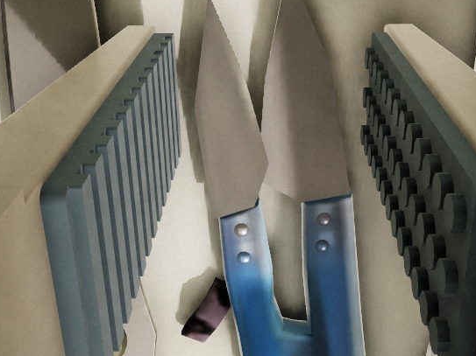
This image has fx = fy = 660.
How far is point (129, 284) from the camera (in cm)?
6.5
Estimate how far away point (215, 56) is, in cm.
10.4
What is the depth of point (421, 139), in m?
0.063
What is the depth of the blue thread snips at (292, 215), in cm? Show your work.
Actual span ~ 2.3 cm
Opposite edges: (220, 228), (353, 206)
Span in pixels = sqrt((353 - 220)**2 + (228 - 206)**2) = 135 px
Depth = focal length * actual span / span in pixels = 660 * 2.3 / 135 = 11.2 cm
